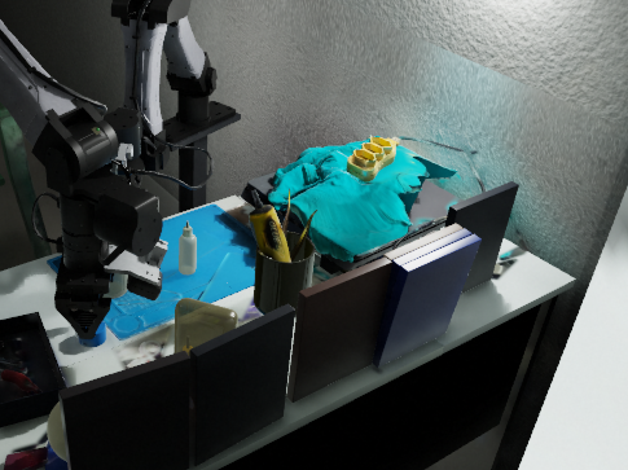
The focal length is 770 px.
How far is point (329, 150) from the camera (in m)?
1.272
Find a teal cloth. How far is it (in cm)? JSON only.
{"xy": [324, 187], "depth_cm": 119.2}
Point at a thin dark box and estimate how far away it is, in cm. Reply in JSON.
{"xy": [244, 407], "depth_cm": 88.7}
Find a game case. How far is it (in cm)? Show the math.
Pixel: (139, 446)
Edges: (66, 451), (188, 412)
Apparent size = sqrt((188 - 66)^2 + (451 - 412)^2) = 128 px
Physical size ≈ 13.4 cm
Depth = focal length * physical size / apparent size = 770 * 13.4 / 128 = 80.6 cm
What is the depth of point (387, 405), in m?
1.122
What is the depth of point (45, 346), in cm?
102.3
